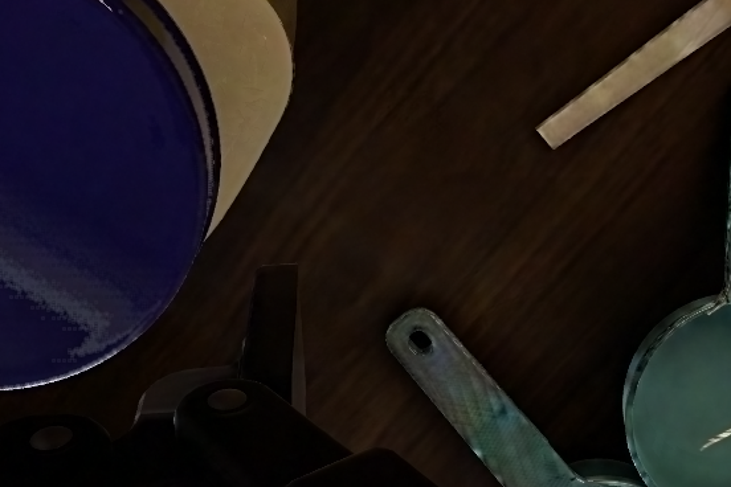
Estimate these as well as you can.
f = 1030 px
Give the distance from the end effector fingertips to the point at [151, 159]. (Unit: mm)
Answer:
About 70 millimeters.
